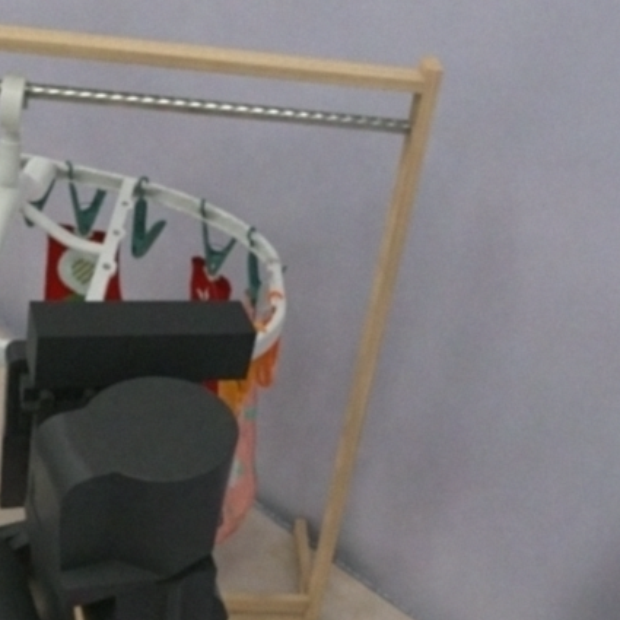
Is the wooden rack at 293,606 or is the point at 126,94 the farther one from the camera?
Of the wooden rack at 293,606 and the point at 126,94, the one with the larger depth is the wooden rack at 293,606.

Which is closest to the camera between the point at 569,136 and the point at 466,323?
For the point at 569,136 versus the point at 466,323, closer to the camera is the point at 569,136.

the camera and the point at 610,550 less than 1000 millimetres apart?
Yes.

